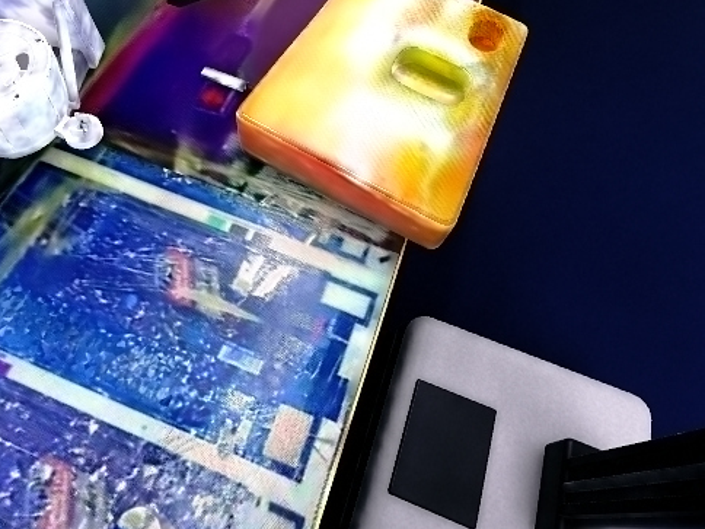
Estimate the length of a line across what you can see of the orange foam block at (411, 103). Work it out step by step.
Real size ≈ 21.9 cm
Edges: (291, 44), (486, 141)
Size in the image = √((486 - 291)² + (141 - 44)²) = 218 px
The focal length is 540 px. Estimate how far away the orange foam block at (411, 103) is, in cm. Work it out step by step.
Depth = focal length · real size / size in the image = 540 · 21.9 / 218 = 54.2 cm
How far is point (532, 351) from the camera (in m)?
1.237
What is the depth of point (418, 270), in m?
1.326
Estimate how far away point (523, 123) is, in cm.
158.9
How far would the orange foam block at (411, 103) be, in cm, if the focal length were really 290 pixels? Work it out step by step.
Depth = focal length · real size / size in the image = 290 · 21.9 / 218 = 29.1 cm
